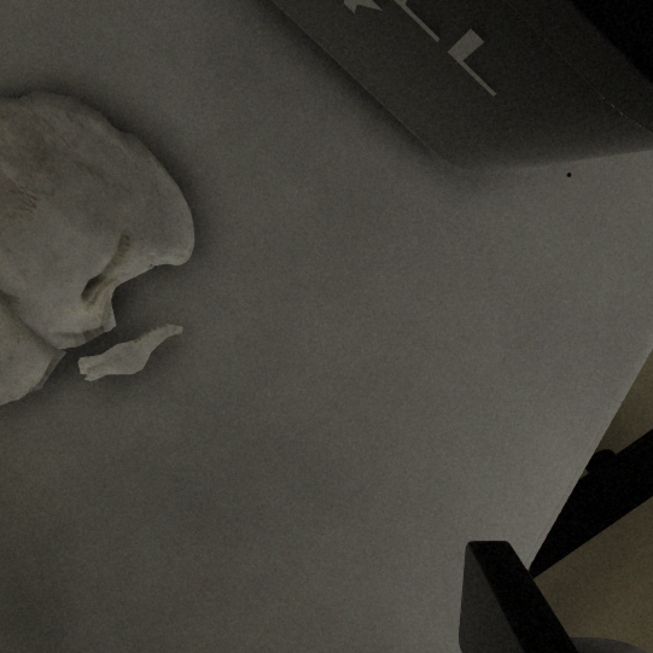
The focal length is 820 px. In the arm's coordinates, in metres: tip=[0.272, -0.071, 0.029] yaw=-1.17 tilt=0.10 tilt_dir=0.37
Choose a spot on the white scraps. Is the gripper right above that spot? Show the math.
White scraps: pixel (28, 196)
Going straight down, the gripper lands at: (238, 424)
Gap right in the picture: about -0.059 m
Gap up in the picture: about 0.071 m
Picture right, in the arm's axes = (cos(yaw), sin(yaw)) = (cos(-1.17), sin(-1.17)) = (0.390, -0.921)
Picture up, in the arm's axes = (-sin(yaw), cos(yaw)) = (0.921, 0.390)
Move = gap right * picture right + gap up * picture up = -0.059 * (0.390, -0.921) + 0.071 * (0.921, 0.390) = (0.042, 0.082) m
Target = tip + move = (0.272, -0.071) + (0.042, 0.082) = (0.314, 0.011) m
Length of the move = sqrt(0.042^2 + 0.082^2) = 0.092 m
Lined up (within 0.02 m)? 0.092 >= 0.02, so no
